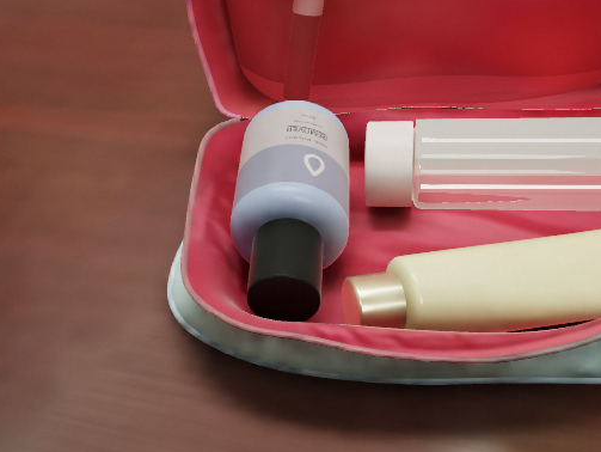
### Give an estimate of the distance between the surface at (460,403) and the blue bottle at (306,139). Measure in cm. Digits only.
11.4

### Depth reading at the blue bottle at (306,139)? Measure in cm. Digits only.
32.3

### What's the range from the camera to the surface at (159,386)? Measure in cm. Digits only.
29.9

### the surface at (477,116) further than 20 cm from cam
Yes

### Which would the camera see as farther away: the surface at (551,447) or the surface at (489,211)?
surface at (489,211)

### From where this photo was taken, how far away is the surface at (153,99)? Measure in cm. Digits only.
44.0

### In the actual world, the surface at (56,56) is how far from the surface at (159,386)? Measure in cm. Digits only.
25.8

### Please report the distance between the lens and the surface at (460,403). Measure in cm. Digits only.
28.6

